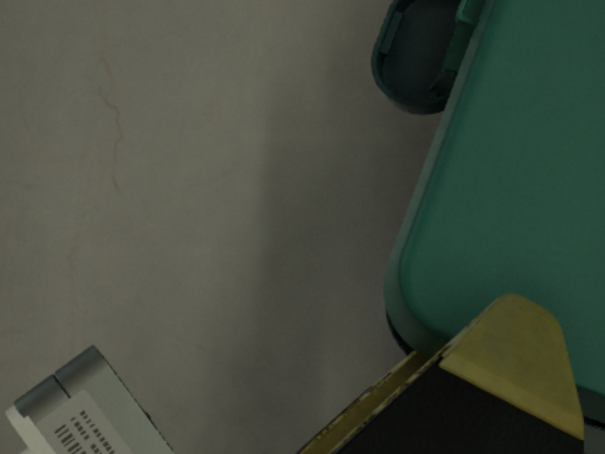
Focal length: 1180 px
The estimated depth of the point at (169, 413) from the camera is 49.4 centimeters.
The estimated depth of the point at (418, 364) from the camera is 33.5 centimeters.
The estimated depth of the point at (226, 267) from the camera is 50.7 centimeters.
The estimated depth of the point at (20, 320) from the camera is 51.6 centimeters.
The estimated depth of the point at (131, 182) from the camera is 52.4 centimeters.
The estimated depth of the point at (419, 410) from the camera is 24.6 centimeters.
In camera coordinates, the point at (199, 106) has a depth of 52.9 centimeters.
